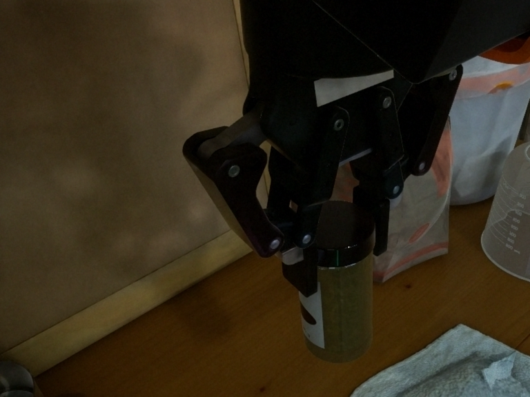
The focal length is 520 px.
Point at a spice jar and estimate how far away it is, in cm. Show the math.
Position in the image: (333, 315)
Opposite edges: (300, 306), (371, 306)
Apparent span = 371 - 300 = 71 px
True span: about 4.0 cm
Distance = focal length * true span / apparent span = 520 * 4.0 / 71 = 29.3 cm
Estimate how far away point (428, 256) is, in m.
0.600
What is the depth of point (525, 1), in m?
0.106
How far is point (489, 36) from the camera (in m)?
0.106
